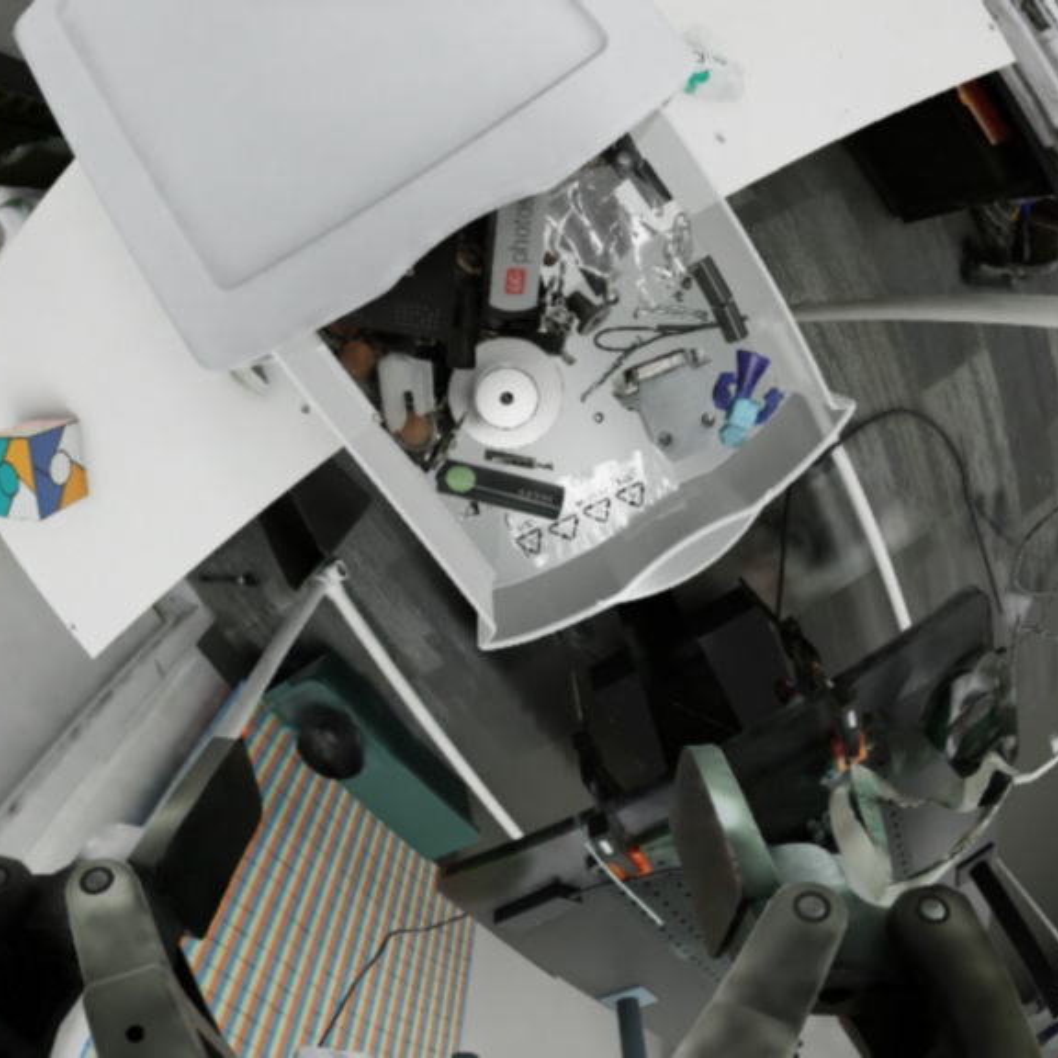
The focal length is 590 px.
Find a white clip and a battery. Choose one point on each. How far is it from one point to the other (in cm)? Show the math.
White clip: at (393, 388), depth ≈ 20.5 cm
Battery: at (471, 489), depth ≈ 22.4 cm
Difference across the image ≈ 4.5 cm
Depth difference = 22.4 - 20.5 = 1.9 cm
Straight-line distance = √(difference across the image² + depth difference²) = √(4.5² + 1.9²) = 4.9 cm
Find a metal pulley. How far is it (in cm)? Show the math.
Position in the image: (495, 392)
Edges: (466, 434), (547, 353)
Size in pixels = √((547 - 466)² + (434 - 353)²) = 115 px
True size ≈ 4.3 cm
Depth = focal length · true size / size in pixels = 590 · 4.3 / 115 = 22.1 cm
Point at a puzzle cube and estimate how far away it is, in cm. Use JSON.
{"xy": [32, 465], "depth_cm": 29.2}
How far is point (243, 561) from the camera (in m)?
1.240
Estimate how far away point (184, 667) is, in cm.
113.2
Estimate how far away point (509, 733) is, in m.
1.391
